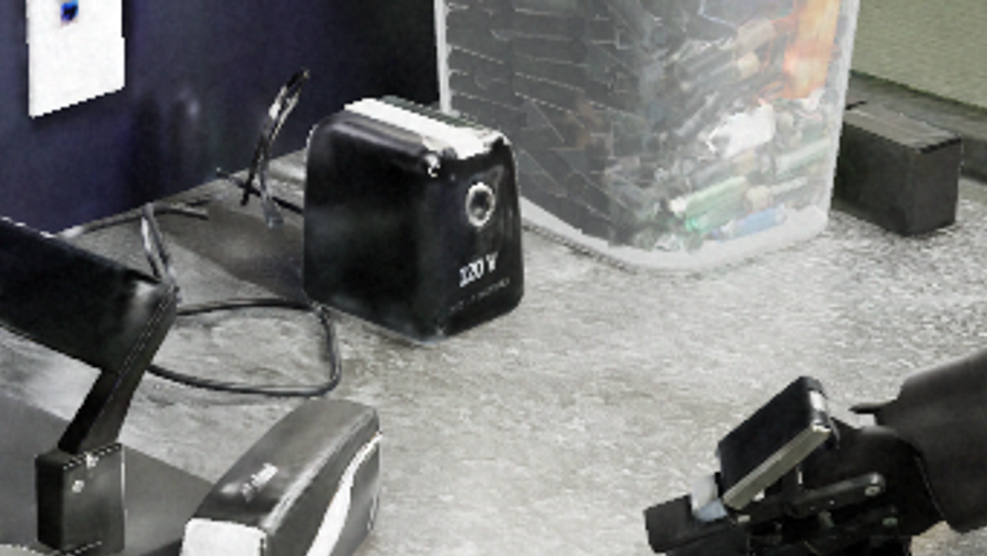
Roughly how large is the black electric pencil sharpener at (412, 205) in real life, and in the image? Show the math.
Real span ≈ 13.3 cm
Opposite edges: (412, 102), (412, 340)
Apparent span = 340 − 102 = 238 px
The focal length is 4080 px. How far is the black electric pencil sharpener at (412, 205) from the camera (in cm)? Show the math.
Depth = focal length × real span ÷ apparent span = 4080 × 13.3 ÷ 238 = 228.0 cm
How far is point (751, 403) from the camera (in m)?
2.10
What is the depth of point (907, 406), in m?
1.76
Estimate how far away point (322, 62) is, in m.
2.42
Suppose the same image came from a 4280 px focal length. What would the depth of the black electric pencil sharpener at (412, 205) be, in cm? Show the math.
Depth = focal length × real span ÷ apparent span = 4280 × 13.3 ÷ 238 = 239.2 cm
